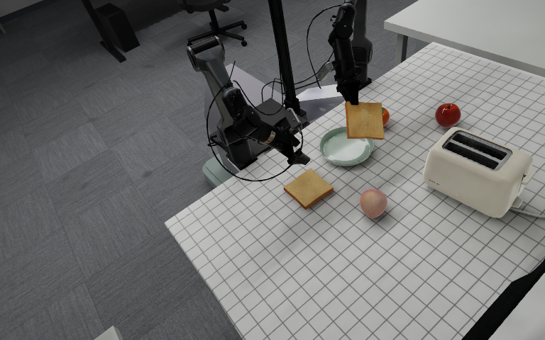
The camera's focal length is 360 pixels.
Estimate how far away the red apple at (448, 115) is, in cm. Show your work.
Real span ≈ 7.8 cm
Opposite edges: (439, 106), (456, 123)
Span in the image = √((456 − 439)² + (123 − 106)²) = 24 px
Depth = focal length × real span ÷ span in the image = 360 × 7.8 ÷ 24 = 117.0 cm
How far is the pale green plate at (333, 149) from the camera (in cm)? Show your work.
Real span ≈ 17.6 cm
Opposite edges: (322, 137), (367, 157)
Span in the image = √((367 − 322)² + (157 − 137)²) = 49 px
Depth = focal length × real span ÷ span in the image = 360 × 17.6 ÷ 49 = 129.3 cm
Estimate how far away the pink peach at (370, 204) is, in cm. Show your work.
Real span ≈ 7.6 cm
Opposite edges: (363, 212), (382, 192)
Span in the image = √((382 − 363)² + (212 − 192)²) = 28 px
Depth = focal length × real span ÷ span in the image = 360 × 7.6 ÷ 28 = 97.7 cm
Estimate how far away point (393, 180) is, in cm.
111.3
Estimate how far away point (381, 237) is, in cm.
98.8
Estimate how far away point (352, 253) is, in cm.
96.9
